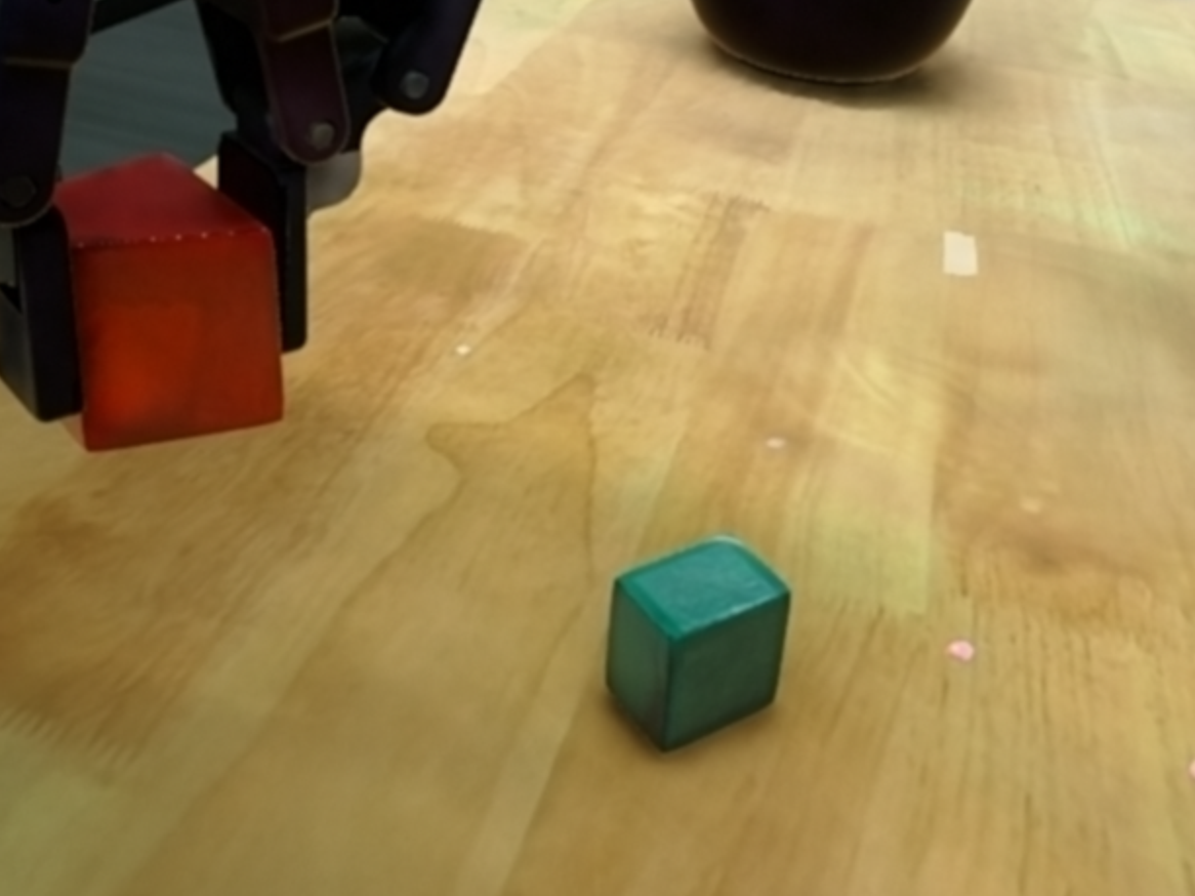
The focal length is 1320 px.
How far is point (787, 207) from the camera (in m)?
0.567
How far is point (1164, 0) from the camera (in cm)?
99.5
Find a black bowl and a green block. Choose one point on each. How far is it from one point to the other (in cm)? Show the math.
Black bowl: pixel (797, 14), depth: about 67.6 cm
Green block: pixel (717, 649), depth: about 28.6 cm
Gap in the image plane: about 22.3 cm
Depth gap = 67.6 - 28.6 = 39.0 cm
Distance = sqrt(gap in the image plane^2 + depth gap^2) = sqrt(22.3^2 + 39.0^2) = 44.9 cm
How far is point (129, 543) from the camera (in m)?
0.332
